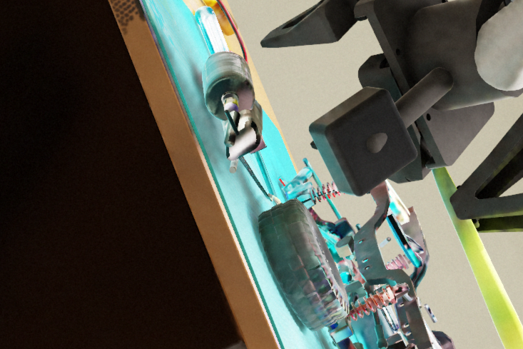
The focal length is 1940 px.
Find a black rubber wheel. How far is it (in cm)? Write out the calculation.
Location: (309, 279)
Opposite edges: (275, 205), (330, 325)
Size in pixels = sqrt((330 - 275)^2 + (325 - 205)^2) = 132 px
Actual size: about 7.5 cm
Distance = focal length * actual size / size in pixels = 1940 * 7.5 / 132 = 110.2 cm
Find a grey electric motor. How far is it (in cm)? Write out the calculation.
Location: (232, 82)
Opposite edges: (209, 111), (255, 96)
Size in pixels = sqrt((255 - 209)^2 + (111 - 96)^2) = 48 px
Actual size: about 2.8 cm
Distance = focal length * actual size / size in pixels = 1940 * 2.8 / 48 = 113.2 cm
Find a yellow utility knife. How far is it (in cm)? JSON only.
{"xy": [496, 292], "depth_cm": 111.2}
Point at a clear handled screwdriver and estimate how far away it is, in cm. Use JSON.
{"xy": [207, 23], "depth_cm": 127.9}
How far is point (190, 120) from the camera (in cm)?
105.8
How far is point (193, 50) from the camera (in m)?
1.20
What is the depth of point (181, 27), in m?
1.20
